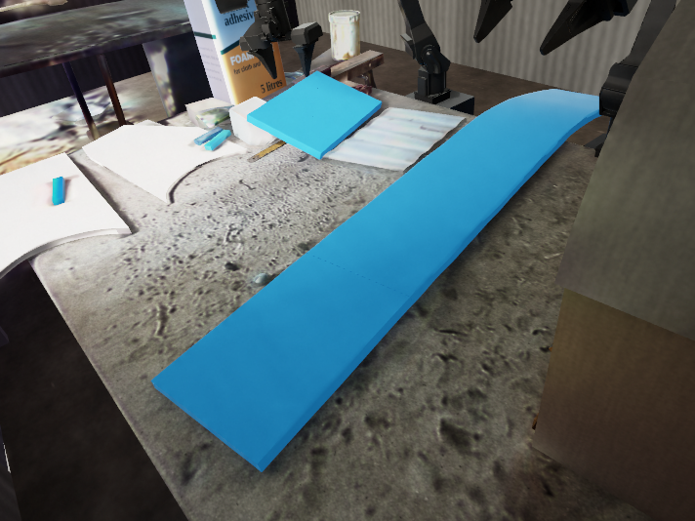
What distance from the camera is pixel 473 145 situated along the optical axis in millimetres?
931

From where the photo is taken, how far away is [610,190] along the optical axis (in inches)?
11.41

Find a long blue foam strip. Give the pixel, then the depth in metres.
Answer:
(457, 190), 0.816 metres

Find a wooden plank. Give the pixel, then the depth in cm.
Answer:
[357,64], 134.7 cm

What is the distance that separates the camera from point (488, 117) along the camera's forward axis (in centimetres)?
102.2

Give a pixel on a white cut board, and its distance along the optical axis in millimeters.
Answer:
(150,163), 1056 millimeters

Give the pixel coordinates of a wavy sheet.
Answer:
(400, 132)

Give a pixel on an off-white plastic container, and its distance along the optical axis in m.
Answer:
[346,32], 1.358 m

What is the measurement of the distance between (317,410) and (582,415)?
0.261 m

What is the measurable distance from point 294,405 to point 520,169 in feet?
1.878

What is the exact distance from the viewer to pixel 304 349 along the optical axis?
22.95 inches

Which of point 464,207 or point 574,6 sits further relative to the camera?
point 464,207

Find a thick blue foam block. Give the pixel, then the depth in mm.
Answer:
[337,114], 1076 mm

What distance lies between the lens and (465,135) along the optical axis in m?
0.969

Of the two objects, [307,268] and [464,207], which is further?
[464,207]

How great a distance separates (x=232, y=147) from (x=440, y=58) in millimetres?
499

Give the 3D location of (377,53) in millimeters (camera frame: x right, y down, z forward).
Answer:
(86, -597, 1407)

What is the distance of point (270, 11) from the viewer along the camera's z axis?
0.968 meters

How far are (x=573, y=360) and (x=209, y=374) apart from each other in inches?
15.36

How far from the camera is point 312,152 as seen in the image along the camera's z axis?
0.983 m

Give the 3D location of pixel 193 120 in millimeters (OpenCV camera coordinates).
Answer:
(-379, -345, 1207)

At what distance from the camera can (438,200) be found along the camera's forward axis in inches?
31.48

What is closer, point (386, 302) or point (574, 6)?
point (574, 6)
